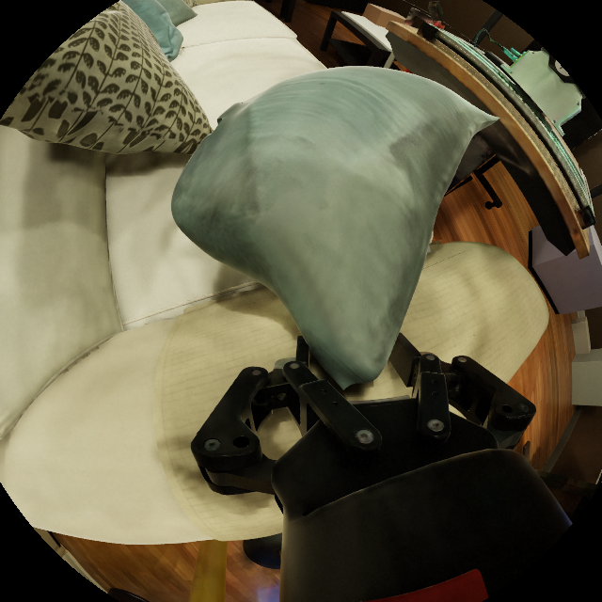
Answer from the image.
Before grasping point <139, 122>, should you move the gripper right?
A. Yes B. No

B. No

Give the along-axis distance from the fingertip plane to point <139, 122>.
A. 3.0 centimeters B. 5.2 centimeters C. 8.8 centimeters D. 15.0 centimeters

C. 8.8 centimeters

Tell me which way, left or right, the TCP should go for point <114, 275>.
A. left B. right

A. left

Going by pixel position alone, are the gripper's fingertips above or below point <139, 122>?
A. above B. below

B. below

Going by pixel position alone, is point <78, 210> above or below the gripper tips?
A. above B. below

A. above

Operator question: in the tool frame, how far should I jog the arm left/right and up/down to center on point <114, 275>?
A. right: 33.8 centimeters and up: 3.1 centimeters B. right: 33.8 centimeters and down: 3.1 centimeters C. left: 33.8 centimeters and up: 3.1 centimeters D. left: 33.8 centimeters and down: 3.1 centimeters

C. left: 33.8 centimeters and up: 3.1 centimeters

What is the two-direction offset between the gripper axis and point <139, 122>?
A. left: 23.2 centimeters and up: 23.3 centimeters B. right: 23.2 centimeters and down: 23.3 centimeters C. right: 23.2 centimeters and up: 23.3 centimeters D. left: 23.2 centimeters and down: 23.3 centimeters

A. left: 23.2 centimeters and up: 23.3 centimeters

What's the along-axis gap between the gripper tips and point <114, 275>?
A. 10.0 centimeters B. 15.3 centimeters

B. 15.3 centimeters

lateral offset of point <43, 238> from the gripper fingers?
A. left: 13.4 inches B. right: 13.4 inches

A. left: 13.4 inches

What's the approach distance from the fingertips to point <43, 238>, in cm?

2.1 centimeters

